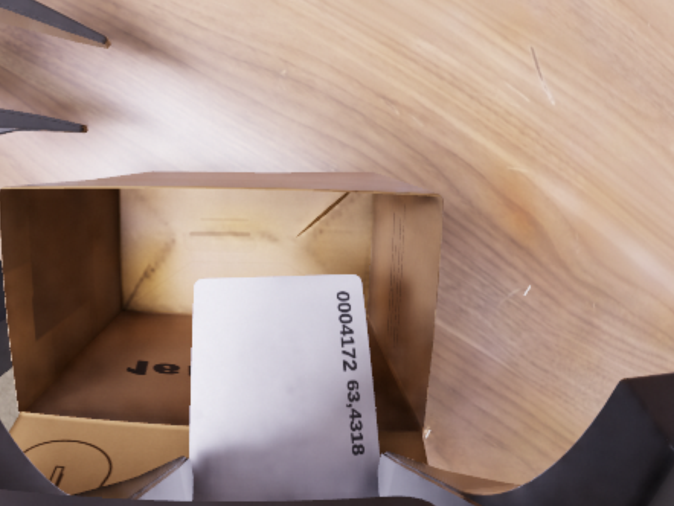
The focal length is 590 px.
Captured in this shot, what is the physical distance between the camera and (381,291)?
12.05 inches

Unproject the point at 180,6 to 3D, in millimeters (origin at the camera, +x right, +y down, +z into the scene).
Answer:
(-89, -146, 318)

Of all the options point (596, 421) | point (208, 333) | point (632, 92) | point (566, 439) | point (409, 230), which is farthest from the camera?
point (566, 439)

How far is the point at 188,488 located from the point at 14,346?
0.317 ft

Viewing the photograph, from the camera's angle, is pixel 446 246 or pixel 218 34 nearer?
pixel 218 34

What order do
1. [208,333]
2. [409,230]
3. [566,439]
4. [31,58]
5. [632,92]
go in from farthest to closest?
[566,439]
[632,92]
[31,58]
[409,230]
[208,333]

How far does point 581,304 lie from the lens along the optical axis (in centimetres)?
36.4

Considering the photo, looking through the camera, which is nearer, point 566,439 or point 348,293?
point 348,293

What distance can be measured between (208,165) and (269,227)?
0.051 metres

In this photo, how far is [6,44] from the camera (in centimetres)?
31.0

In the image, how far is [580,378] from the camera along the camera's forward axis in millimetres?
372

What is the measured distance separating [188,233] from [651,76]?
319mm

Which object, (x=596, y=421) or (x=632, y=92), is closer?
(x=596, y=421)

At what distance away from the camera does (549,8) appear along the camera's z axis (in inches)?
13.21

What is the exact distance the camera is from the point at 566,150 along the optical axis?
349mm

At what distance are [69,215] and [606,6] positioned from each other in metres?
0.346

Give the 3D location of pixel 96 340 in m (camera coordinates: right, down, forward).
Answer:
(-0.124, 0.046, 0.284)

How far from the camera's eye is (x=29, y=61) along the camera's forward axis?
0.313 metres

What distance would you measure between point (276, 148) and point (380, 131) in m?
0.061

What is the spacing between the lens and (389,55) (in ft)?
1.090

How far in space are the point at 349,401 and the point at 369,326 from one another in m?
0.168

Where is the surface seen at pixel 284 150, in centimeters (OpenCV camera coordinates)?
(-3.0, -5.9, 33.5)

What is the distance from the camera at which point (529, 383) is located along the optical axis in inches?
14.53
